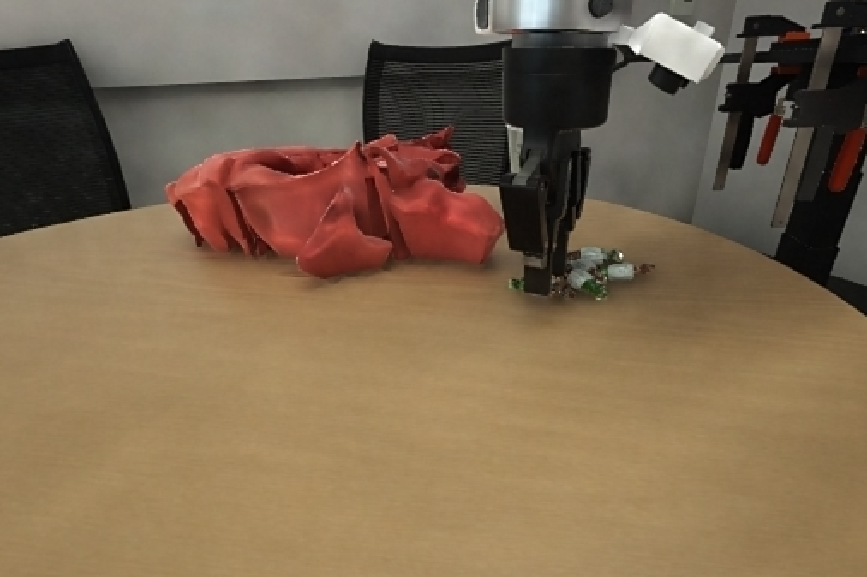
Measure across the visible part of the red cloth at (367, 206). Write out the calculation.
True size: about 29.9 cm
Endpoints: (187, 226), (477, 194)
Size in pixels = sqrt((477 - 187)^2 + (226 - 194)^2) = 292 px
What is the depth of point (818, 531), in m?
0.197
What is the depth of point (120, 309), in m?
0.379
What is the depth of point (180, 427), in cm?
25.6
